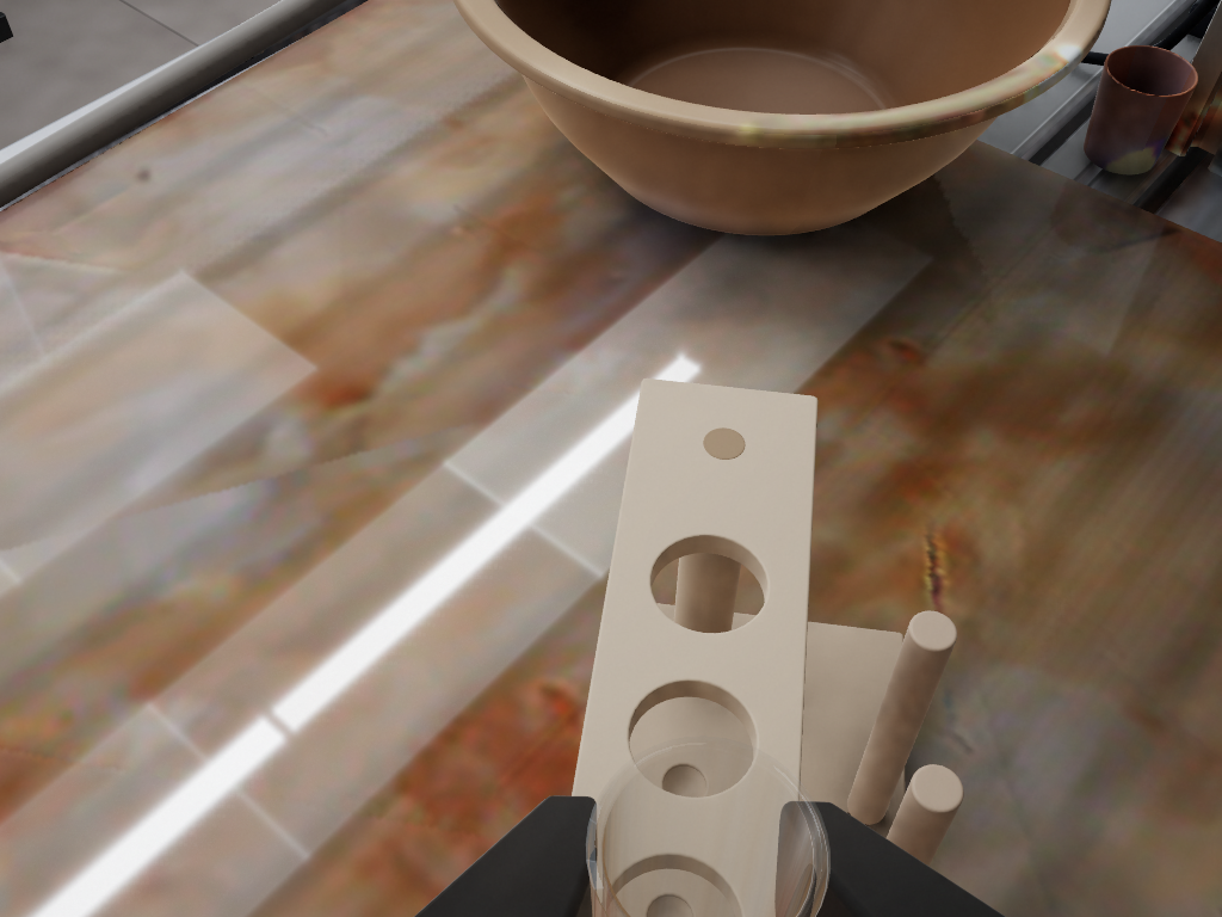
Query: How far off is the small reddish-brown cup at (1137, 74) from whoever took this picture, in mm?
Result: 420 mm.
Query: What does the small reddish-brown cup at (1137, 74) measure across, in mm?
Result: 27 mm.
